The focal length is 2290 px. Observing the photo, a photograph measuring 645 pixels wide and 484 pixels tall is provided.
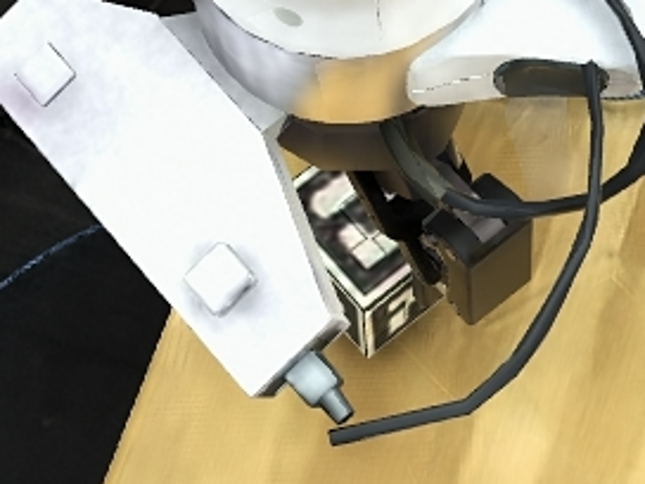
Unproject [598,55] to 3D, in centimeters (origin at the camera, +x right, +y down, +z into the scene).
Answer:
(7.4, -5.0, 61.5)

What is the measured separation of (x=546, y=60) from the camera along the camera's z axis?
24.21 inches

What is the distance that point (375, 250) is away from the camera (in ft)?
2.615

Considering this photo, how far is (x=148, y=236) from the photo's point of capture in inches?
25.00

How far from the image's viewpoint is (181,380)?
842 millimetres

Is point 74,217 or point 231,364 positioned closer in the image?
point 231,364

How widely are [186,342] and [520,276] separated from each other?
15.9 cm

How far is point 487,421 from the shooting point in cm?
83.1

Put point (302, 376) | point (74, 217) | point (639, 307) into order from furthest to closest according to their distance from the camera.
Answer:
1. point (74, 217)
2. point (639, 307)
3. point (302, 376)

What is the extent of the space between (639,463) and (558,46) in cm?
25.3

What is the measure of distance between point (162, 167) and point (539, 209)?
0.106 m

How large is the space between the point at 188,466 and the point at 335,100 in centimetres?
24.5

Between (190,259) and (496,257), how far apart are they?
0.118 m

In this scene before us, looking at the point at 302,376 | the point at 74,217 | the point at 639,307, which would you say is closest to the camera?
the point at 302,376

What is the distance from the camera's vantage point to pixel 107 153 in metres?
0.642

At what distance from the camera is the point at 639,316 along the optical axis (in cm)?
84.3

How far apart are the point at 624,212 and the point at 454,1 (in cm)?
28.3

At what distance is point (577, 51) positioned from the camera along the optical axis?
0.614 metres

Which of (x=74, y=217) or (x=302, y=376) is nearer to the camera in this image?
(x=302, y=376)

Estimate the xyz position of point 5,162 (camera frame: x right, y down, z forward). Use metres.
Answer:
(-0.232, -0.058, 1.670)

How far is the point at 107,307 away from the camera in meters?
1.628

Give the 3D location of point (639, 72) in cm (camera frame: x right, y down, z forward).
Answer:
(8.4, -4.5, 61.0)
